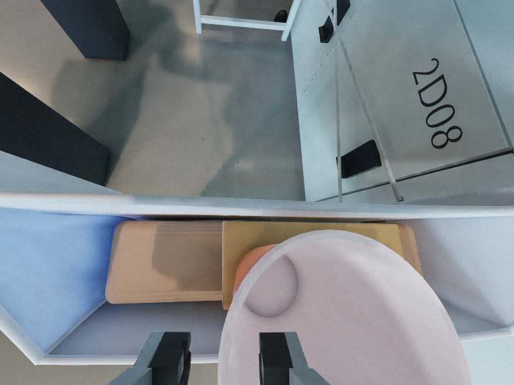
How far is the point at (385, 351) from the end effector fingertips? 8 cm
Quick one: fingertip distance to the point at (375, 287)? 8 cm
